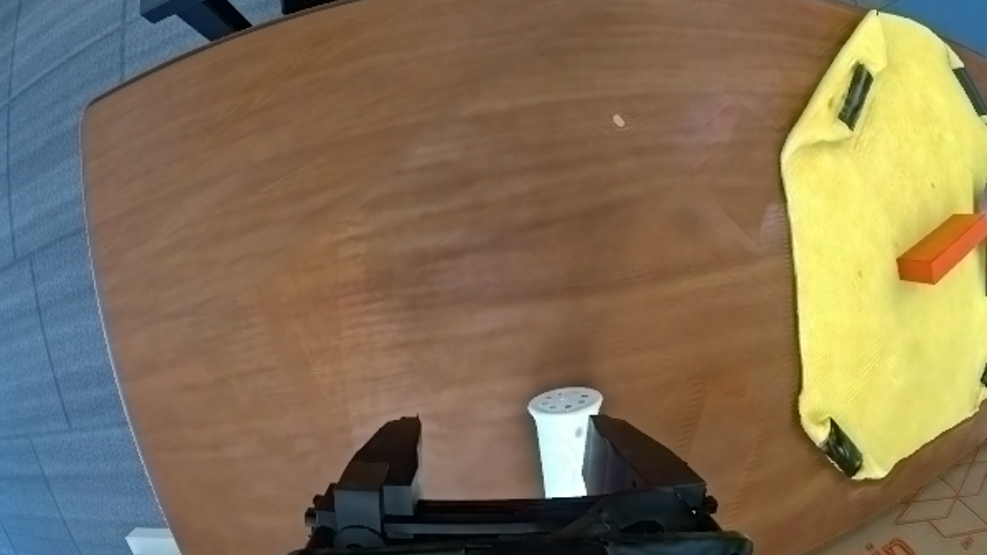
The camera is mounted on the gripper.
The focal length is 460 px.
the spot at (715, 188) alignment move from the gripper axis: Right 9.9 cm, up 9.5 cm
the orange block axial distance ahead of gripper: 2.5 cm
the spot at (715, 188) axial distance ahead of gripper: 4.9 cm
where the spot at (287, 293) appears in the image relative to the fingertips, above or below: Above
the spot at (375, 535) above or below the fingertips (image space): Below
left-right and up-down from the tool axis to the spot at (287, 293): Left 8.6 cm, up 4.7 cm
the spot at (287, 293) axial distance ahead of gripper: 4.9 cm
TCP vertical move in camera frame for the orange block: Up
